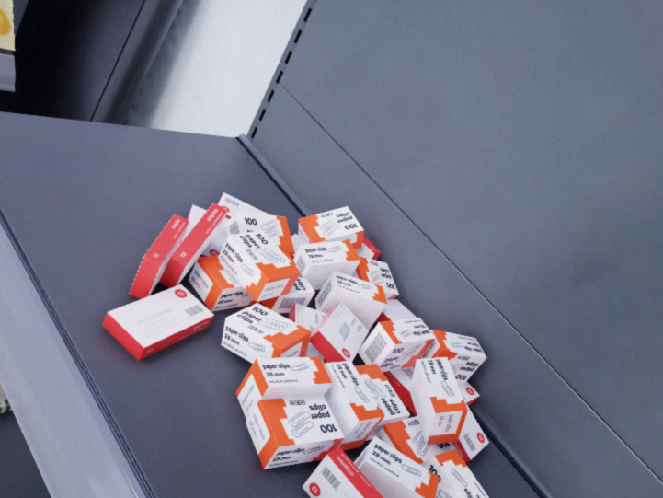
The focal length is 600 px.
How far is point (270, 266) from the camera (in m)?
0.46
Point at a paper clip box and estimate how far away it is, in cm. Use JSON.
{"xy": [210, 279], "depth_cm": 46.0}
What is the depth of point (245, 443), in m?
0.39
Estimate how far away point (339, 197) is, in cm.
63.6
